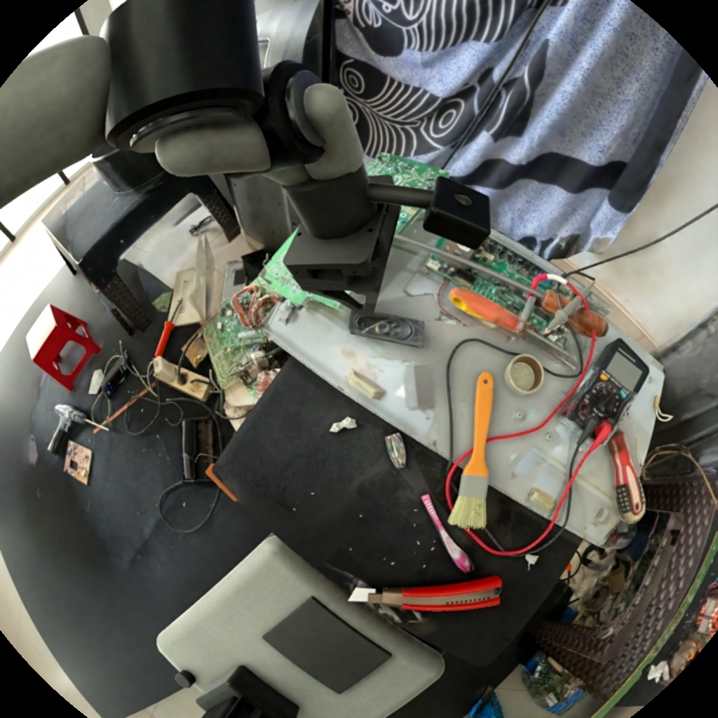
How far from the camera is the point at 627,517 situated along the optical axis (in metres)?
0.240

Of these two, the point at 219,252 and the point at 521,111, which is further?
the point at 219,252

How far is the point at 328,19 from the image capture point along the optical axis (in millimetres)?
275

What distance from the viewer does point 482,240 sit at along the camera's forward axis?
17.9cm

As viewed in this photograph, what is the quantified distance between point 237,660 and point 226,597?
0.157 metres

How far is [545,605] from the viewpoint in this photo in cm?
54.5

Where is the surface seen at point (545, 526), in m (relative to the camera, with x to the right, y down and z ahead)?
(0.237, 0.214, 0.305)

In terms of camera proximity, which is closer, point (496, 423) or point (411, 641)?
point (496, 423)

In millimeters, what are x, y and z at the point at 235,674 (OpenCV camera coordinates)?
(-231, 589, 327)

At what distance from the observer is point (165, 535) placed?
2.105 feet

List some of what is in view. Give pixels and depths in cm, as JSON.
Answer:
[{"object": "red utility knife", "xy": [474, 597], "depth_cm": 26.1}, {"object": "cream plastic casing", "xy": [193, 284], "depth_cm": 92.1}, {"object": "dark grey oblong block", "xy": [401, 334], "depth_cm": 34.4}, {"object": "black multimeter", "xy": [585, 404], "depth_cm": 28.3}]

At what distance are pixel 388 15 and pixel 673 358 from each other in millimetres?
740

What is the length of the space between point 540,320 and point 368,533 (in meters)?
0.327

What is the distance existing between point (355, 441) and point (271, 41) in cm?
66.6

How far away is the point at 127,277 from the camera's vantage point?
0.990m

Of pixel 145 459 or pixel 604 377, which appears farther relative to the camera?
pixel 145 459

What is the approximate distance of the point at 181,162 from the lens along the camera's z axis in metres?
0.083

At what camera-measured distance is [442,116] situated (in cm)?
35.0
